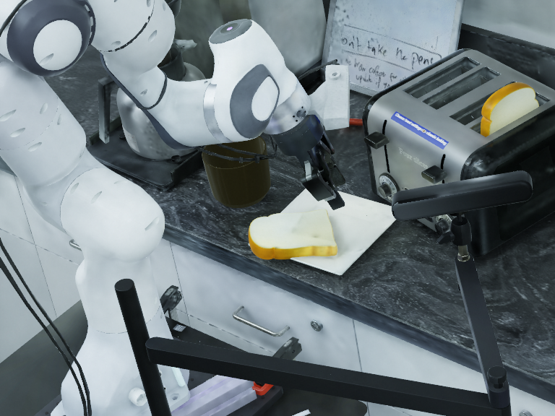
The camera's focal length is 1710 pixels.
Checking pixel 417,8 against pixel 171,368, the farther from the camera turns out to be pixel 417,8.
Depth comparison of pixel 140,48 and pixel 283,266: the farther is pixel 283,266.
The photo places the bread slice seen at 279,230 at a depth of 2.71 meters.
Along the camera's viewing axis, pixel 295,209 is 2.79 meters out.
